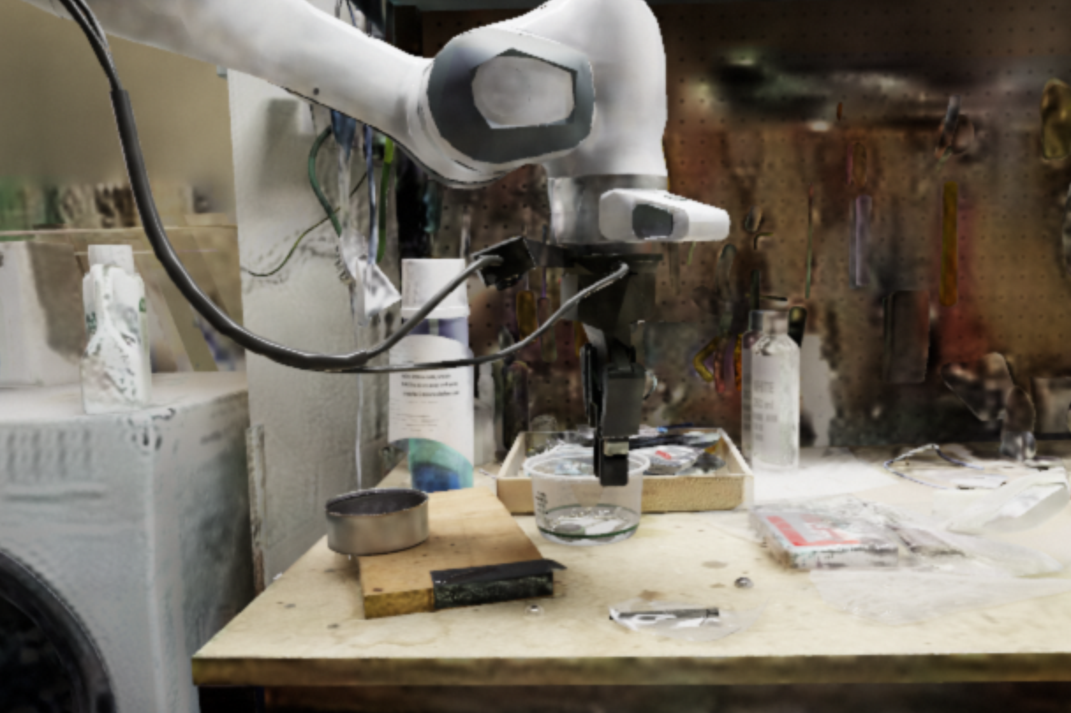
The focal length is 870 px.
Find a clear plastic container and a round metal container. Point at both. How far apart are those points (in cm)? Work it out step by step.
Clear plastic container: at (555, 490), depth ≈ 75.8 cm
Round metal container: at (361, 520), depth ≈ 68.6 cm
Gap in the image plane ≈ 15.1 cm
Depth gap = 75.8 - 68.6 = 7.2 cm
Distance = √(gap in the image plane² + depth gap²) = √(15.1² + 7.2²) = 16.7 cm
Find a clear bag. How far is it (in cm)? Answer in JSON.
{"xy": [939, 544], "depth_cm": 69.1}
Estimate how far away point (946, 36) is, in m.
1.077
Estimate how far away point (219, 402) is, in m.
1.346
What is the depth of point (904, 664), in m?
0.544
